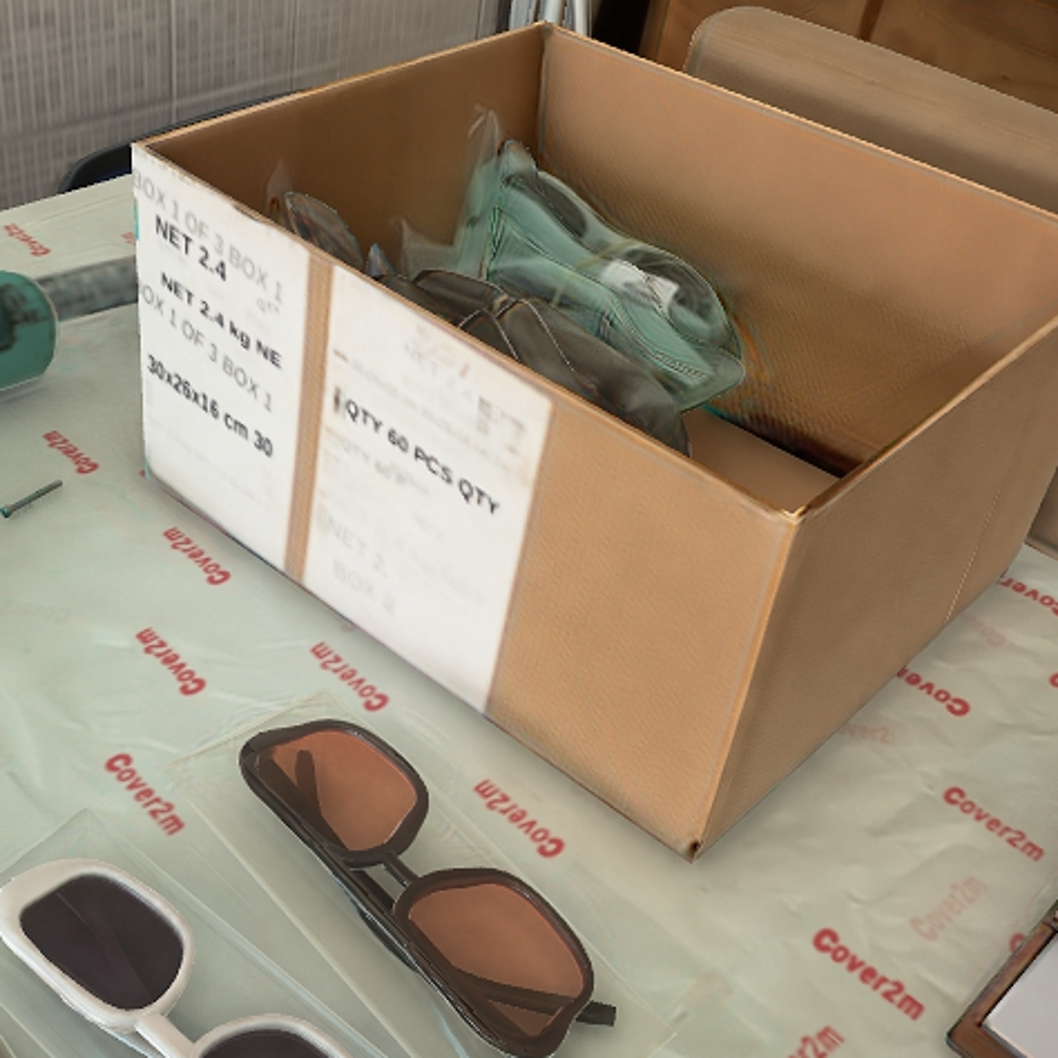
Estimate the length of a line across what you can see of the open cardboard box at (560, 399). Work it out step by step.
Real size ≈ 37.5 cm
Endpoints: (134, 213), (988, 587)
Size in the image = √((988 - 134)² + (587 - 213)²) = 932 px
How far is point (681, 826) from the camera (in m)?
0.50
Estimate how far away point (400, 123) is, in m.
0.65
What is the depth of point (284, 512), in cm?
58.4
